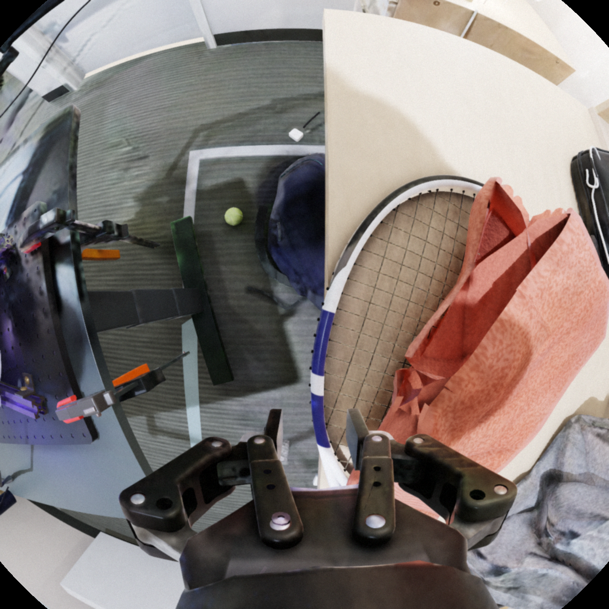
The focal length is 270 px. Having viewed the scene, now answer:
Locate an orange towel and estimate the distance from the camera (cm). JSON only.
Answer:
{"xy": [537, 272], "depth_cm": 13.9}

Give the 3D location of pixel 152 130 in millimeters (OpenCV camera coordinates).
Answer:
(-688, -787, 936)

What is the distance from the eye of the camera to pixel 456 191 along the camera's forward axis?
8.93 inches

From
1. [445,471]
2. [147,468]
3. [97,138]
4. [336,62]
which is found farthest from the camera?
[97,138]

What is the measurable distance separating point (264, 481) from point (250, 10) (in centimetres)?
152.5

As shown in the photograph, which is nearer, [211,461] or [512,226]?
[211,461]

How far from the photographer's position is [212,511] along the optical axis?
1019 mm

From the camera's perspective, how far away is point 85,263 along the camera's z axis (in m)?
0.956

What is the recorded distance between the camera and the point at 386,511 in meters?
0.061

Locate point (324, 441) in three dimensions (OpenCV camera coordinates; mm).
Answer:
(18, 119, 219)

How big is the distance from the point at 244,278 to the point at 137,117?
3.258 feet

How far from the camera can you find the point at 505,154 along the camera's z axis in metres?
0.234

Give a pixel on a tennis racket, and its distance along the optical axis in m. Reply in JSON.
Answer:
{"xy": [340, 477], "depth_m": 0.220}

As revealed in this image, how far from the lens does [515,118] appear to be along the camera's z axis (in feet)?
0.762

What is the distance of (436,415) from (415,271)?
132 millimetres

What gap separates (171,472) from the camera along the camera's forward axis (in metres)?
0.080

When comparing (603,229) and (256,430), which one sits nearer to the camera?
(603,229)

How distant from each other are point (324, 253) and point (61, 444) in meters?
0.799

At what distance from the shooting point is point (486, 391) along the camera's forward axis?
0.153 meters
